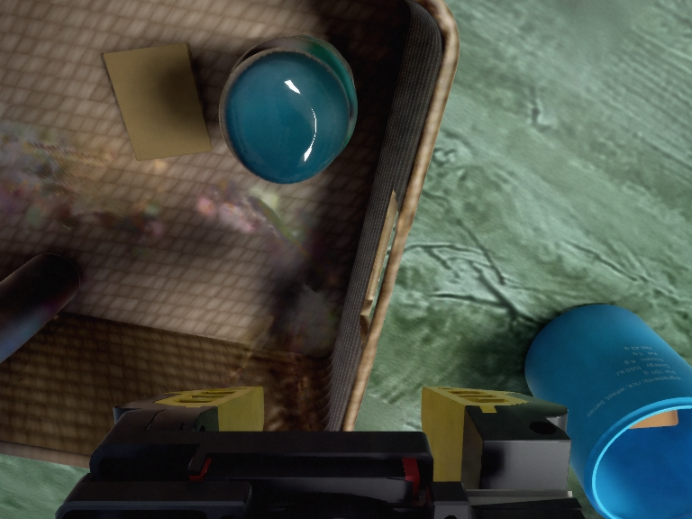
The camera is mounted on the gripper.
Q1. Who's farther from the camera here, the point at (445, 300) or the flat tan block seen at (154, 102)?
A1. point at (445, 300)

Q2. At what distance from the camera does the point at (231, 308) appear in cm? Roughly is fine.
A2. 39

Q3. Estimate the distance between the camera and the small dark bottle seen at (53, 277). (in cm) Roughly is fine.
A3. 35

Q4. How long would a straight line from the flat tan block seen at (154, 102) to the point at (277, 291) be in cm? Roughly is fine.
A4. 14

Q5. Between the small dark bottle seen at (53, 277) and the point at (290, 223), how far is it in cm? Roughly is fine.
A5. 15

Q6. For my depth test, please say which of the point at (547, 149) and the point at (359, 385) is the farther object.
A6. point at (547, 149)

Q7. Estimate depth: the point at (277, 291). (in cm) Roughly is fine.
A7. 39

